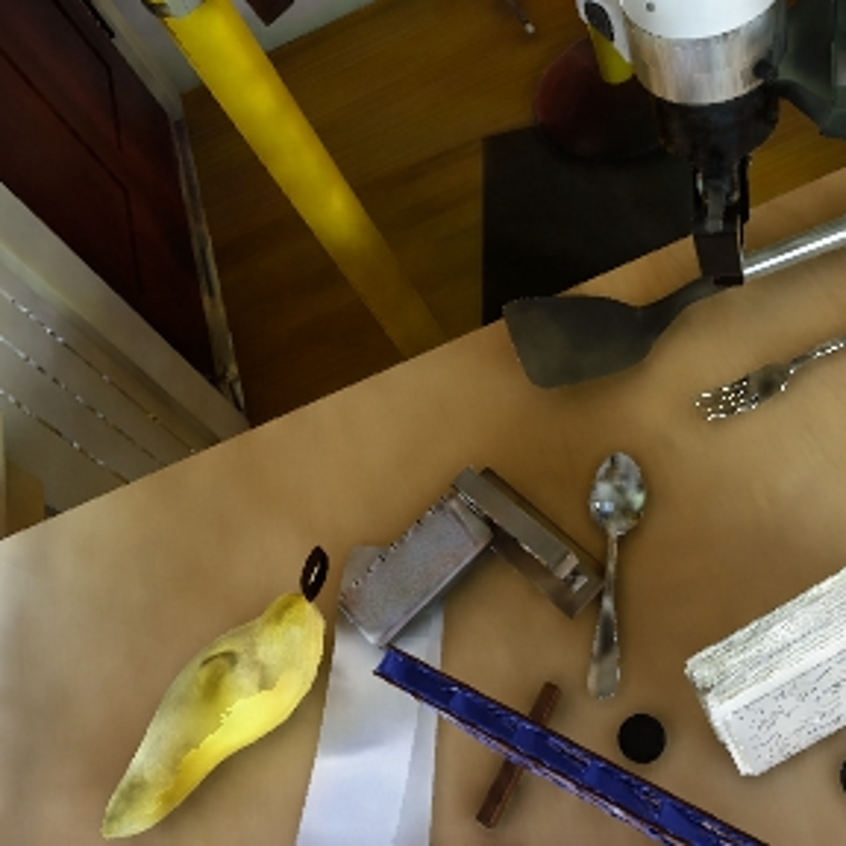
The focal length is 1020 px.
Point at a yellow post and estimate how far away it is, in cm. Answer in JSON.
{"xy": [201, 36], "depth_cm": 90.9}
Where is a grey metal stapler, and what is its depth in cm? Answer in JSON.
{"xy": [586, 577], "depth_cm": 73.2}
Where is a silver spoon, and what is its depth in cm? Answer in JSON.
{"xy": [615, 503], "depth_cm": 75.5}
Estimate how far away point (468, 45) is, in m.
2.164
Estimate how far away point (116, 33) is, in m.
2.096
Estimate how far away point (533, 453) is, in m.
0.795
